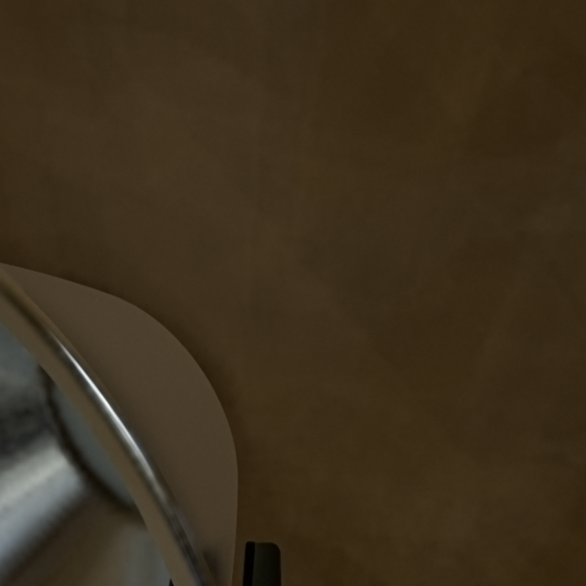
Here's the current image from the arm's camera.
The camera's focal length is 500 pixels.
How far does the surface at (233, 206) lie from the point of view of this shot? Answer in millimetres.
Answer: 141mm.
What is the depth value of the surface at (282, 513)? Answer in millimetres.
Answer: 214mm.
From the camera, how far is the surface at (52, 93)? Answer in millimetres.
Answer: 137mm.
